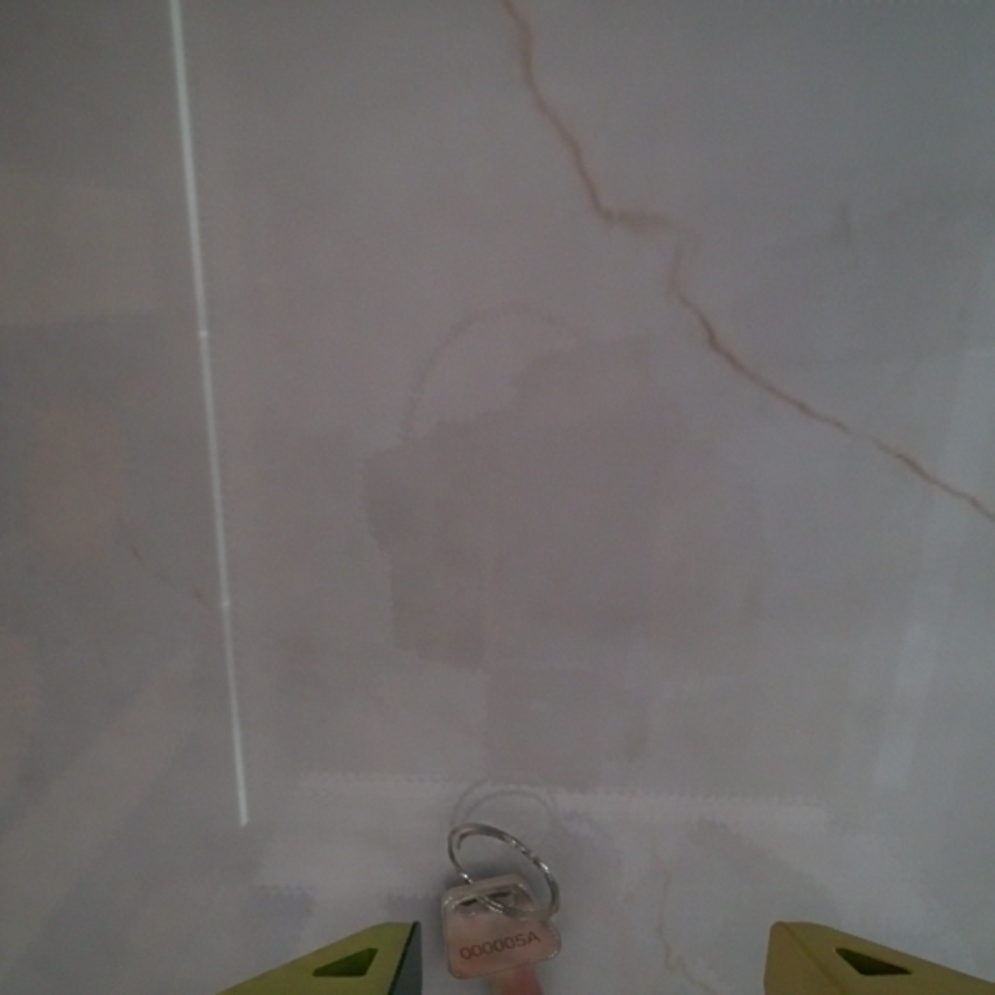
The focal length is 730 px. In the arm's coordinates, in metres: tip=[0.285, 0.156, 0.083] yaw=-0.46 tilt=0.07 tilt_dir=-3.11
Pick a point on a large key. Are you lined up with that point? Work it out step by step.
Large key: pixel (502, 924)
Going straight down, the gripper lands at: (579, 757)
Gap right in the picture ≈ -0.014 m
Gap up in the picture ≈ -0.036 m
Picture right, in the arm's axes = (cos(yaw), sin(yaw)) = (cos(-0.46), sin(-0.46)) = (0.896, -0.444)
Picture up, in the arm's axes = (-sin(yaw), cos(yaw)) = (0.444, 0.896)
Move = gap right × picture right + gap up × picture up = -0.014 × (0.896, -0.444) + (-0.036) × (0.444, 0.896) = (-0.029, -0.026) m
New position = tip + move = (0.285, 0.156) + (-0.029, -0.026) = (0.256, 0.130) m
Distance to move = √((-0.029)² + (-0.026)²) = 0.039 m
Lined up (within 0.02 m)? 0.039 ≥ 0.02, so no
